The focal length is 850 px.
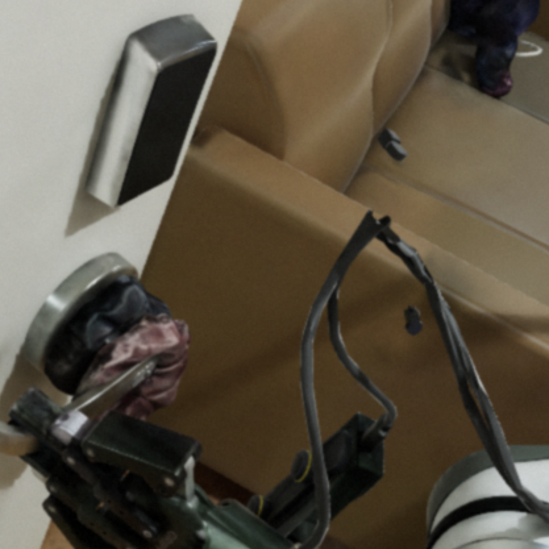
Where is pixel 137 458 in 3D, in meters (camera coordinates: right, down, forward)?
(-0.070, 0.094, 0.422)

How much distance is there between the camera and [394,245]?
0.404 metres

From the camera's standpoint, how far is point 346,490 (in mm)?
478

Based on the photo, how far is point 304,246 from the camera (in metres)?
1.202

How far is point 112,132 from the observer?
0.425 meters

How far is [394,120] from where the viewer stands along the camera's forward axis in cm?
201.5

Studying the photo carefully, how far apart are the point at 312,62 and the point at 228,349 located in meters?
0.465

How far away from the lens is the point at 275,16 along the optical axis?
1.267 metres

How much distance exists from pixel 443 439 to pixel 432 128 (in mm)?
950

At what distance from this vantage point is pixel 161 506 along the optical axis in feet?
1.441

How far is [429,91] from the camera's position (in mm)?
2182

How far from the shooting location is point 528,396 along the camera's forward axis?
1210 mm

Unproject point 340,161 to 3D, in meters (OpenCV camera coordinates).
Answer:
(0.119, -0.208, 1.609)

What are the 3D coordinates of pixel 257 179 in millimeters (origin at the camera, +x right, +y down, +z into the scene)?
(-26, -130, 1191)
